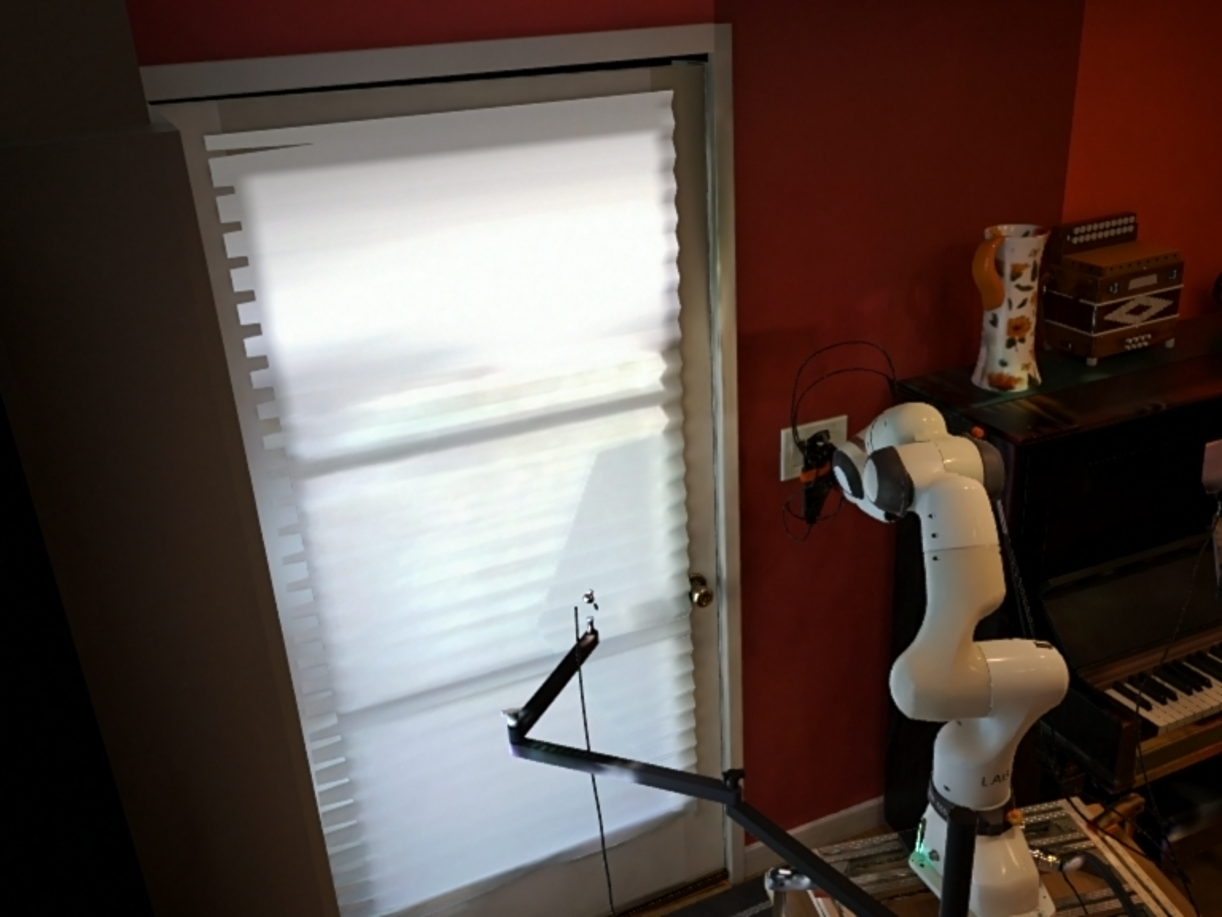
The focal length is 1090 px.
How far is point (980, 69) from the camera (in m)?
2.29
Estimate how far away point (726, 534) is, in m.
2.43
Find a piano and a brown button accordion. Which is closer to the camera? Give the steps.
Piano: pixel (1031, 427), depth ≈ 216.4 cm
Brown button accordion: pixel (1105, 266), depth ≈ 238.2 cm
Compare the depths: 216.4 < 238.2
Closer to the camera: piano
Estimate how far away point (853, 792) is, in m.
2.92
